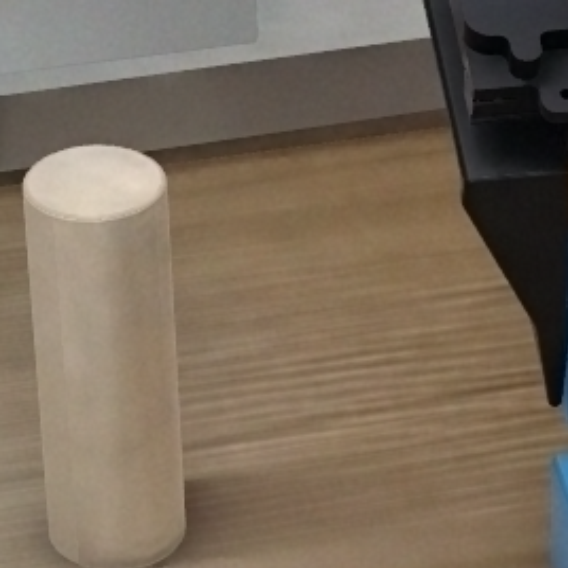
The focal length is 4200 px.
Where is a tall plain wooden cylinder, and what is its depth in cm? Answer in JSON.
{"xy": [123, 412], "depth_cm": 87.5}
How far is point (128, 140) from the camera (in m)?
1.043
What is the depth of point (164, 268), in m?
0.865
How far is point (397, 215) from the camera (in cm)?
101.7
